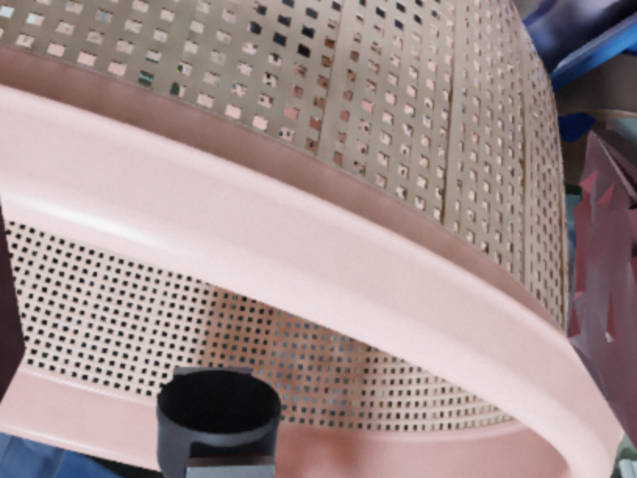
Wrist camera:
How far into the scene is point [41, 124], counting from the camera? Its depth is about 158 millimeters.
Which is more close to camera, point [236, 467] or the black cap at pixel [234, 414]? Point [236, 467] is closer.
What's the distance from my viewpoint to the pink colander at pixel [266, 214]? Estimated at 168 millimeters.
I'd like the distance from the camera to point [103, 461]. About 1645 millimeters.
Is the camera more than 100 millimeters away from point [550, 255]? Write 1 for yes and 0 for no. 1
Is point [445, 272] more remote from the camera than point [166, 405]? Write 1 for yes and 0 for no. 0
